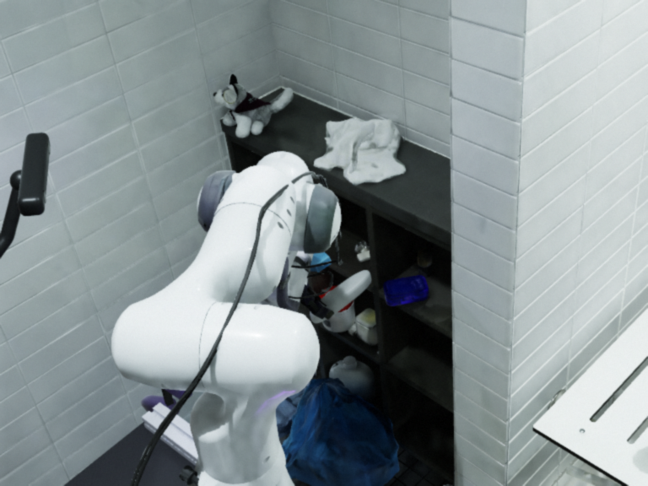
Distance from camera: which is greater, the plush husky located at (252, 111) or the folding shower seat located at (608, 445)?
the plush husky

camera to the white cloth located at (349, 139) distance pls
~1.96 metres

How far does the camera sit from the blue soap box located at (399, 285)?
~2.02 metres

